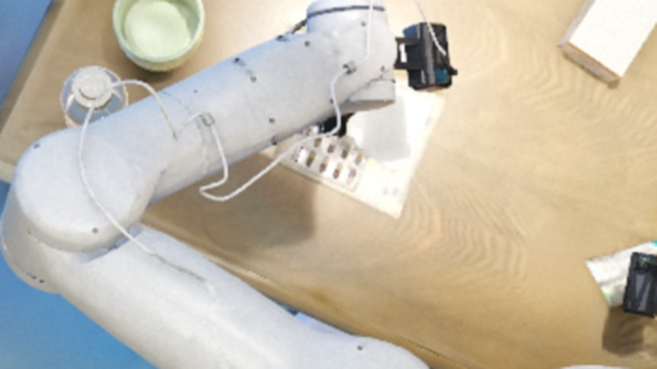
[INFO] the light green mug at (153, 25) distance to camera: 1.7 metres
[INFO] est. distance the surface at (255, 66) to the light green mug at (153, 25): 0.5 metres
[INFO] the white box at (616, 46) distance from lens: 1.8 metres
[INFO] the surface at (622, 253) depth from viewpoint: 1.8 metres
